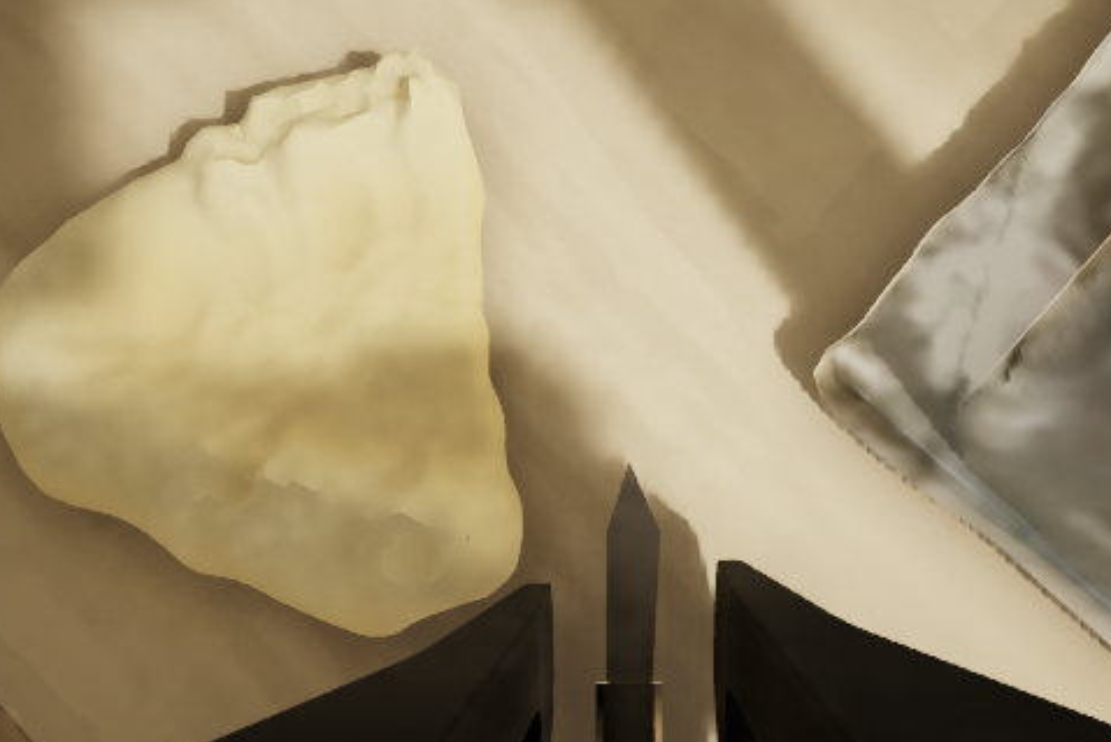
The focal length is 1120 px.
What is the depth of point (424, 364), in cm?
12.8
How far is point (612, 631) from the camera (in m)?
0.122
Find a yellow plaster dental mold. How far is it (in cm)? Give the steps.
Pixel: (159, 350)
Endpoints: (190, 138), (347, 630)
Size in pixels = sqrt((347 - 190)^2 + (630 - 138)^2) = 516 px
Real size ≈ 5.6 cm
Depth = focal length * real size / size in pixels = 1120 * 5.6 / 516 = 12.2 cm
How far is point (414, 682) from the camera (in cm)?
7.7
